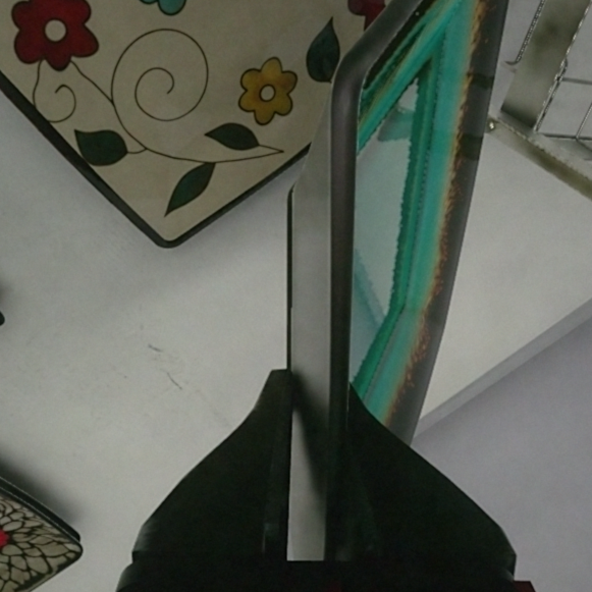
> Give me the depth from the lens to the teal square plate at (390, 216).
Approx. 217 millimeters
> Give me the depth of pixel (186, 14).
Approx. 333 millimeters
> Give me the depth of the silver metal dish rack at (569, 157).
Approx. 359 millimeters
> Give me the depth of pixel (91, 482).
Approx. 533 millimeters
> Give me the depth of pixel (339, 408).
Approx. 114 millimeters
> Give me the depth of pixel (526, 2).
Approx. 435 millimeters
